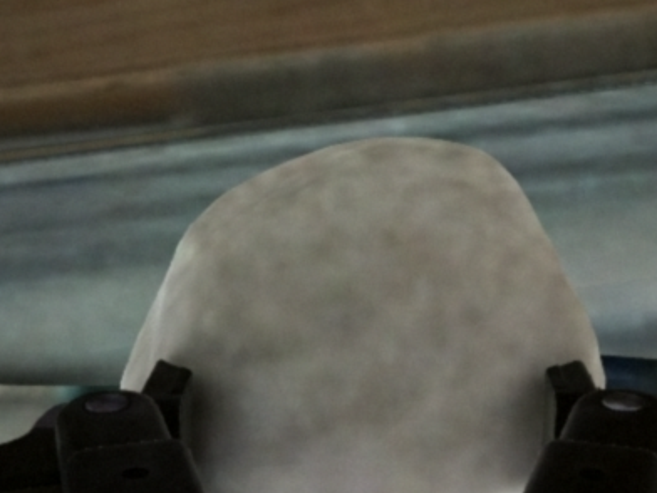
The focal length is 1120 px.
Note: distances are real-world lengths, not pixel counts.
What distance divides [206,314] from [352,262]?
0.071 feet

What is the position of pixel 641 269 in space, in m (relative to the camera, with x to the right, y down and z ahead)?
(0.091, 0.007, 0.321)

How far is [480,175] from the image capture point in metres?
0.158

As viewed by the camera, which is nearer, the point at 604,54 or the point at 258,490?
the point at 258,490

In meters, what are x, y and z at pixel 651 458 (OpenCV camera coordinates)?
(0.031, 0.020, 0.105)

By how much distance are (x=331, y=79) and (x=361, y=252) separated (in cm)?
28.6

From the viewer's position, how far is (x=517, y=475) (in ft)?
0.490

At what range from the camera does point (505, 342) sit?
0.144 metres

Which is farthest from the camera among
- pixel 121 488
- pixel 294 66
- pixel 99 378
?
pixel 294 66

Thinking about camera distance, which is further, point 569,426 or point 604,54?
point 604,54

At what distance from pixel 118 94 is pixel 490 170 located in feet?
0.932

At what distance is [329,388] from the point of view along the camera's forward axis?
0.465 ft

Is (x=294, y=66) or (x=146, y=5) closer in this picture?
(x=294, y=66)

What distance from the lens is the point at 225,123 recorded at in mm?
433

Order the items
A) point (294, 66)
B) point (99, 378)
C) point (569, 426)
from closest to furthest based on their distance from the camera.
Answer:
point (569, 426), point (99, 378), point (294, 66)

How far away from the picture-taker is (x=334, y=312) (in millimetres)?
144

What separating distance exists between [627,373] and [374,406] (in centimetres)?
19.9

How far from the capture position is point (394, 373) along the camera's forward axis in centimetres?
14.1

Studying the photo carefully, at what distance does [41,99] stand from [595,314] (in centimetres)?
22.2

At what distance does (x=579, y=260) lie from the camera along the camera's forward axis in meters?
0.322

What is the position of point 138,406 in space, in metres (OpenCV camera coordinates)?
(-0.022, 0.019, 0.131)

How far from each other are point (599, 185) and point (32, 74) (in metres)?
0.215

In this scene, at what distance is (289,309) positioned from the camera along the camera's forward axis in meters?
0.146
